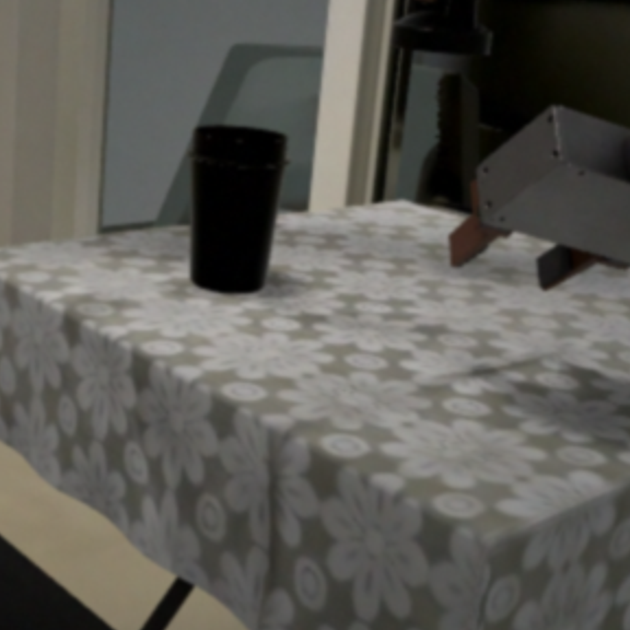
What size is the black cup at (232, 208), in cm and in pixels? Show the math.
Actual size ≈ 15.1 cm
Opposite edges: (224, 292), (241, 126)
Size in pixels = √((241 − 224)² + (292 − 126)²) = 167 px
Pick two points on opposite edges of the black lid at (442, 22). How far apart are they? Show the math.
Actual size ≈ 7.5 cm
Opposite edges: (394, 22), (478, 22)
Size in pixels = 478 − 394 = 84 px
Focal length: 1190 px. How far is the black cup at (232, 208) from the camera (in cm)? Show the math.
Depth = focal length × actual size / size in pixels = 1190 × 15.1 / 167 = 107.6 cm
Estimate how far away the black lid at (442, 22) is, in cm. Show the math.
Depth = focal length × actual size / size in pixels = 1190 × 7.5 / 84 = 106.2 cm
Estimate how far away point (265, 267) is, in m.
1.026
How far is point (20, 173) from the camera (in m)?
2.376
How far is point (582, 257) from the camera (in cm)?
85.9
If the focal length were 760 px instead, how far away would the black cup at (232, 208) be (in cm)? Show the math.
Depth = focal length × actual size / size in pixels = 760 × 15.1 / 167 = 68.7 cm
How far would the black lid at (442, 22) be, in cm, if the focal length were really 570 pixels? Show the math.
Depth = focal length × actual size / size in pixels = 570 × 7.5 / 84 = 50.9 cm
